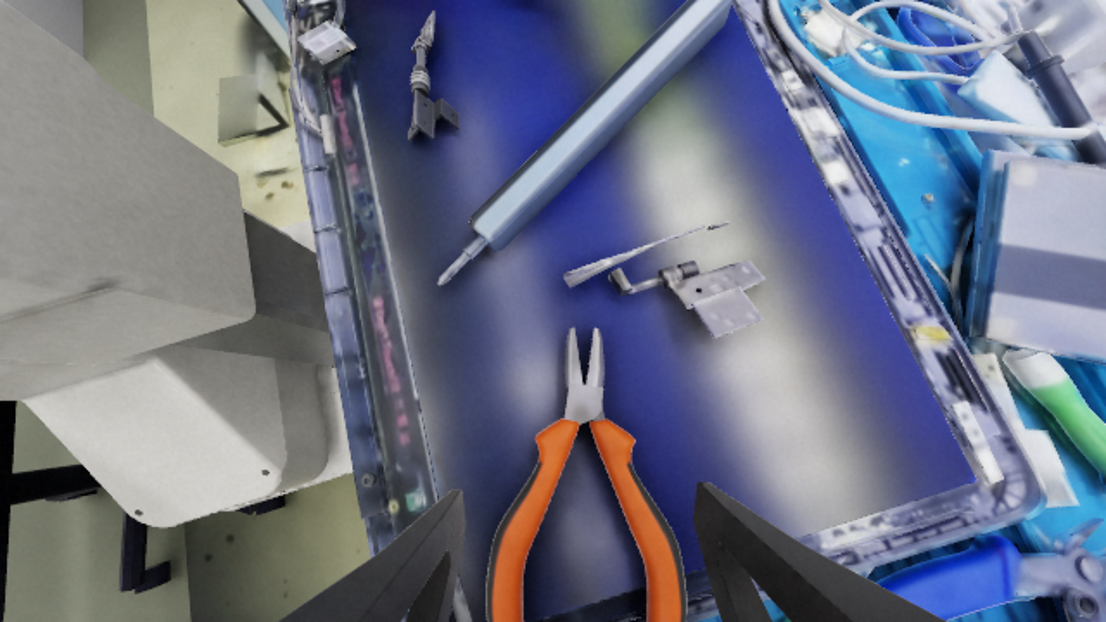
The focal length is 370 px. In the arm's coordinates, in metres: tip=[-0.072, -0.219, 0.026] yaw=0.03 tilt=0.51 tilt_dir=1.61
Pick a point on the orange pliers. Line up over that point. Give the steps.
Orange pliers: at (522, 524)
Where the gripper would land: (572, 471)
Error right in the picture ~ -0.020 m
Error up in the picture ~ -0.016 m
Picture right, in the arm's axes = (cos(yaw), sin(yaw)) = (cos(0.03), sin(0.03)) = (1.000, 0.030)
Picture up, in the arm's axes = (-sin(yaw), cos(yaw)) = (-0.030, 1.000)
Move = error right * picture right + error up * picture up = -0.020 * (1.000, 0.030) + (-0.016) * (-0.030, 1.000) = (-0.020, -0.017) m
Goal = tip + move = (-0.072, -0.219) + (-0.020, -0.017) = (-0.092, -0.236) m
Distance to move = sqrt((-0.020)**2 + (-0.017)**2) = 0.026 m
Lined up before moving (within 0.02 m)? 0.026 >= 0.02, so no
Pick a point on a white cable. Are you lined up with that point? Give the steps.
White cable: at (1017, 130)
Where the gripper would land: (572, 471)
Error right in the picture ~ 0.200 m
Error up in the picture ~ 0.144 m
Picture right, in the arm's axes = (cos(yaw), sin(yaw)) = (cos(0.03), sin(0.03)) = (1.000, 0.030)
Picture up, in the arm's axes = (-sin(yaw), cos(yaw)) = (-0.030, 1.000)
Move = error right * picture right + error up * picture up = 0.200 * (1.000, 0.030) + 0.144 * (-0.030, 1.000) = (0.196, 0.150) m
Goal = tip + move = (-0.072, -0.219) + (0.196, 0.150) = (0.124, -0.069) m
Distance to move = sqrt(0.196**2 + 0.150**2) = 0.247 m
Lined up (within 0.02 m)? 0.247 >= 0.02, so no
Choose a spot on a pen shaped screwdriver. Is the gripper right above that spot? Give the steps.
Pen shaped screwdriver: at (489, 227)
Where the gripper would land: (572, 471)
Error right in the picture ~ -0.034 m
Error up in the picture ~ 0.101 m
Picture right, in the arm's axes = (cos(yaw), sin(yaw)) = (cos(0.03), sin(0.03)) = (1.000, 0.030)
Picture up, in the arm's axes = (-sin(yaw), cos(yaw)) = (-0.030, 1.000)
Move = error right * picture right + error up * picture up = -0.034 * (1.000, 0.030) + 0.101 * (-0.030, 1.000) = (-0.037, 0.100) m
Goal = tip + move = (-0.072, -0.219) + (-0.037, 0.100) = (-0.109, -0.119) m
Distance to move = sqrt((-0.037)**2 + 0.100**2) = 0.107 m
Lined up (within 0.02 m)? 0.107 >= 0.02, so no
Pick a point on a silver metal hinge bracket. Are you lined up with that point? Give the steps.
Silver metal hinge bracket: at (420, 116)
Where the gripper would land: (572, 471)
Error right in the picture ~ -0.068 m
Error up in the picture ~ 0.158 m
Picture right, in the arm's axes = (cos(yaw), sin(yaw)) = (cos(0.03), sin(0.03)) = (1.000, 0.030)
Picture up, in the arm's axes = (-sin(yaw), cos(yaw)) = (-0.030, 1.000)
Move = error right * picture right + error up * picture up = -0.068 * (1.000, 0.030) + 0.158 * (-0.030, 1.000) = (-0.073, 0.156) m
Goal = tip + move = (-0.072, -0.219) + (-0.073, 0.156) = (-0.145, -0.063) m
Distance to move = sqrt((-0.073)**2 + 0.156**2) = 0.172 m
Lined up (within 0.02 m)? 0.172 >= 0.02, so no
